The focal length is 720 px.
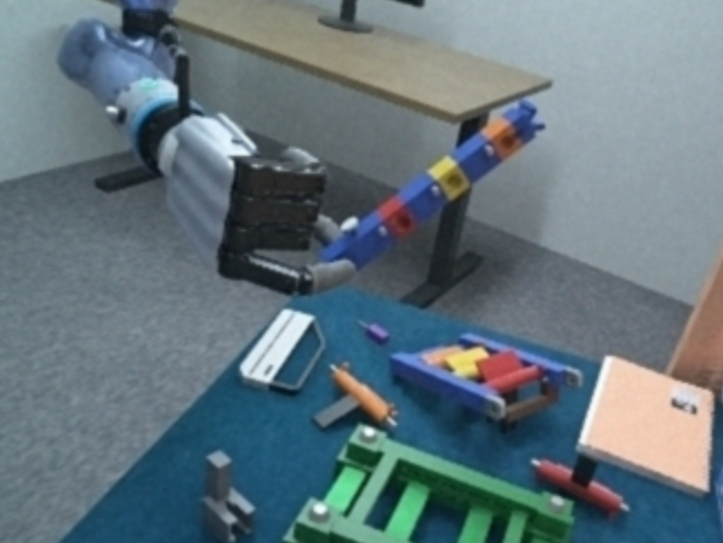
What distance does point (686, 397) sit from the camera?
2.949 ft

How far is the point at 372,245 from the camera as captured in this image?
1.683 feet

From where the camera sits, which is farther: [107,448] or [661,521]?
[107,448]

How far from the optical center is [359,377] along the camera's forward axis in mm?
867

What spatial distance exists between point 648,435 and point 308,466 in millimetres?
405

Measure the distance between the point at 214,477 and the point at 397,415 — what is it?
0.823 ft

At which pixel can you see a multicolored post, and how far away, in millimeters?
(370,243), 512 millimeters

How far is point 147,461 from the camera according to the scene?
2.308 ft

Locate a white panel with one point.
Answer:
[268,354]

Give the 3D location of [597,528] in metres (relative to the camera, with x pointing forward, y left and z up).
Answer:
(0.695, -0.239, -0.262)

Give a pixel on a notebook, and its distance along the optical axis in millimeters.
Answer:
(666, 443), 808 millimeters

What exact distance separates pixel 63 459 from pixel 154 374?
0.357 m

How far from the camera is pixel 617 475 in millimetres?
770

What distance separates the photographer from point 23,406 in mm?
1788

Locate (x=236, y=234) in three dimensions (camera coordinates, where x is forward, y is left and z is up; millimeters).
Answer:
(457, 75, 21)

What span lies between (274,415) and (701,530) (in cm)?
47.1

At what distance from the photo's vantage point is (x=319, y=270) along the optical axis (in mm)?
480

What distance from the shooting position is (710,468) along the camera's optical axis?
801 mm
